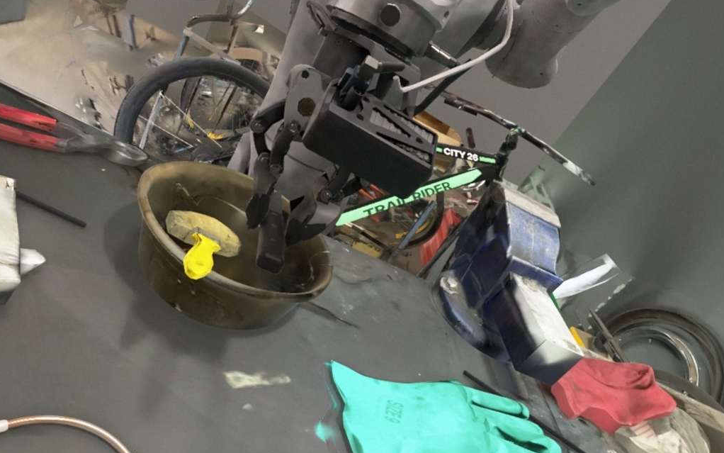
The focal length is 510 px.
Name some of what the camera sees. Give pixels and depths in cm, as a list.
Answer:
- thin black rod (541, 423): 56.9 cm
- blue bench vise (459, 296): 66.1 cm
- red rag (601, 400): 63.4 cm

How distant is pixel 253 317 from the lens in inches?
16.44

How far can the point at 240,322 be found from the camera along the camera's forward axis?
41.8cm

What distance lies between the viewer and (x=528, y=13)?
27.95 inches

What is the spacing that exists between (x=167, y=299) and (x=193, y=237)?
55mm

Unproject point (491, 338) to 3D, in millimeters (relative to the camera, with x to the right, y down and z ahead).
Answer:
(157, 136, 631)

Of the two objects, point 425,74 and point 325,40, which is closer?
point 325,40

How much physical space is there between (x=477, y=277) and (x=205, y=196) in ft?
1.206

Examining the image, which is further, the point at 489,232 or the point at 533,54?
the point at 533,54

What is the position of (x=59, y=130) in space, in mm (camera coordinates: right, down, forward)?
(-315, -100, 513)

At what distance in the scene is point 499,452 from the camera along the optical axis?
0.470 m

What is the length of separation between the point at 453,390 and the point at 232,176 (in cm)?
31.0

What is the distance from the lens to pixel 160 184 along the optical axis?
1.481ft

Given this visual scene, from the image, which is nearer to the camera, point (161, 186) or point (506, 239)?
point (161, 186)

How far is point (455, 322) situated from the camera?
25.01 inches

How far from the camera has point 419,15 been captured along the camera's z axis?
32.4 cm

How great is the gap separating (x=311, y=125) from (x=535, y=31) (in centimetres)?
57.9

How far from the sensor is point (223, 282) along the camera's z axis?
37.3cm
